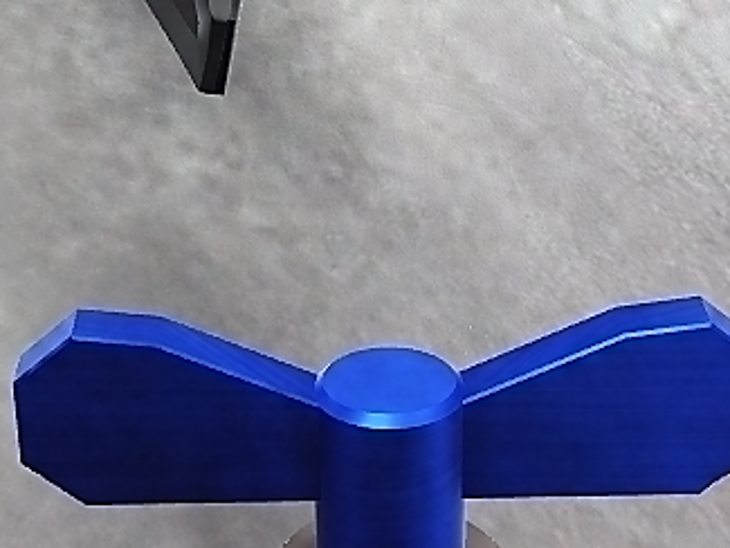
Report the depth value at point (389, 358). ~0.182 meters
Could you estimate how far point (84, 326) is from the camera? ~0.174 meters
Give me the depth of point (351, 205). ~0.546 meters
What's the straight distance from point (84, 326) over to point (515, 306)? ~0.399 meters
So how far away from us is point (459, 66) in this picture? ~0.627 meters
